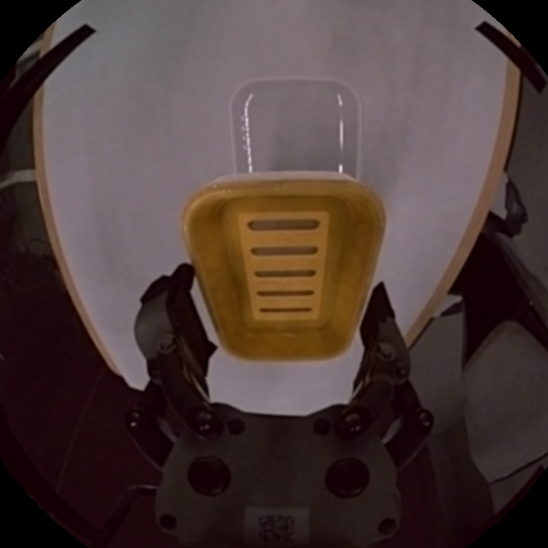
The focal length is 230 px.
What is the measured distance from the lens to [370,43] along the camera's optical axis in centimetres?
10.5

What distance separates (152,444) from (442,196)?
0.28 metres

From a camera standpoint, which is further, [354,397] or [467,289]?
[467,289]

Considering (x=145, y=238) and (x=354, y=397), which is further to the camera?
(x=145, y=238)

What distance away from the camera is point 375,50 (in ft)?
0.35

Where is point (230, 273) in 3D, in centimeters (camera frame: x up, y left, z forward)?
(0.0, 2.7, 14.0)

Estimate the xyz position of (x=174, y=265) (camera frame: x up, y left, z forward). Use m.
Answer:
(0.009, 0.106, 0.230)

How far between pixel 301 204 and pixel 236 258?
0.05m

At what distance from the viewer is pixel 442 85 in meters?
0.11

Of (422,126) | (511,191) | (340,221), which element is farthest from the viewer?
(511,191)

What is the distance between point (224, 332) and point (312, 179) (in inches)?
4.33

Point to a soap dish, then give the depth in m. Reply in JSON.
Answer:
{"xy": [305, 301], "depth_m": 0.155}

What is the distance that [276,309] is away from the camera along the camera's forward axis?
17.0cm

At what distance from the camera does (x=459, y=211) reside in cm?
18.3

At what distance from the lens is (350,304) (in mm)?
134

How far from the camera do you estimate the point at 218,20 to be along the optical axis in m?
0.10

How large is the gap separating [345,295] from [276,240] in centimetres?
5.5

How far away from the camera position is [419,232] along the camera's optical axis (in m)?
0.20
